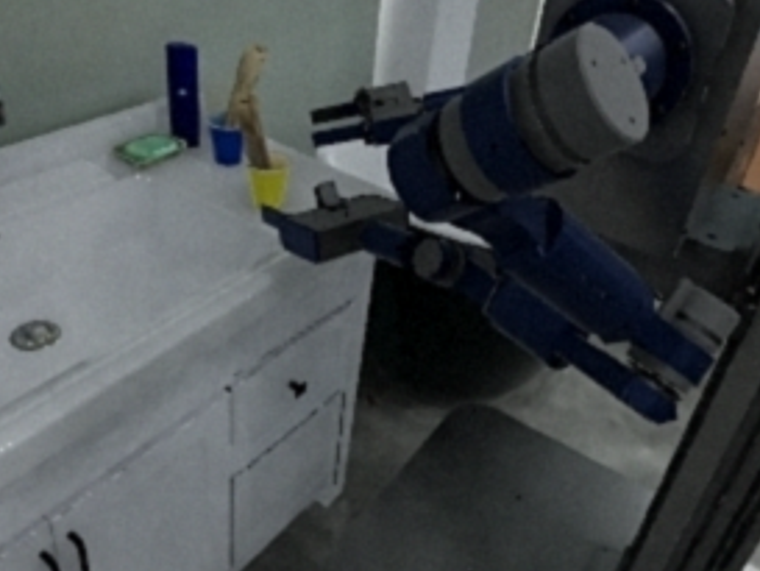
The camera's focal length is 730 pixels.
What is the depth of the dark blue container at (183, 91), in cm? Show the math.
Actual size ≈ 17.7 cm
Endpoints: (180, 41), (186, 141)
Apparent size = sqrt((186 - 180)^2 + (141 - 41)^2) = 100 px
Distance = focal length * actual size / apparent size = 730 * 17.7 / 100 = 129.2 cm
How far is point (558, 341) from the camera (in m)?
0.717
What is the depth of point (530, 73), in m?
0.416
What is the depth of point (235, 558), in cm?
126.7
